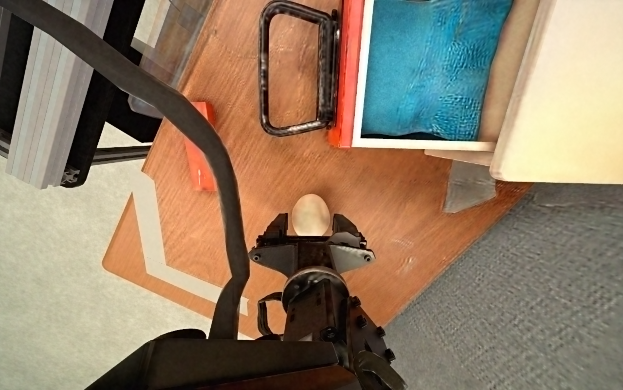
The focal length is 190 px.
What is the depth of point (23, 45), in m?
0.219
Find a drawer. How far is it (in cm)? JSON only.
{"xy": [337, 31], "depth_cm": 13.4}
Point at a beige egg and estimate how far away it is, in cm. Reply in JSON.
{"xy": [303, 213], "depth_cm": 20.3}
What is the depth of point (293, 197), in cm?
23.3
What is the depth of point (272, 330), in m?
0.296
